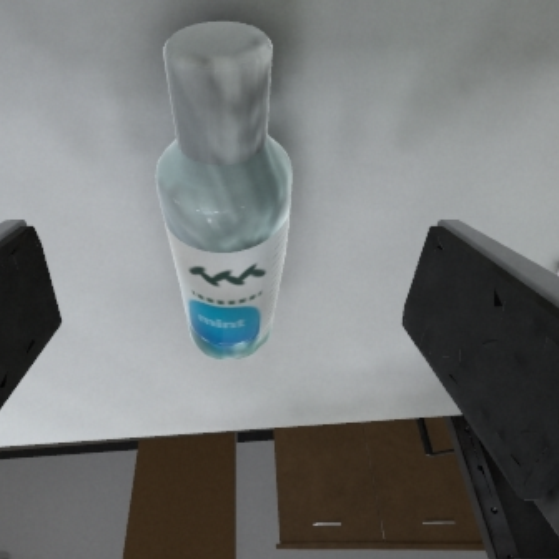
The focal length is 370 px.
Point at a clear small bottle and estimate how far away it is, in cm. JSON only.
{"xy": [232, 227], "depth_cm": 10.2}
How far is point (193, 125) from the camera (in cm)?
8.8
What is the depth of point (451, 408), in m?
0.345
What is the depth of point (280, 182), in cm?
10.2
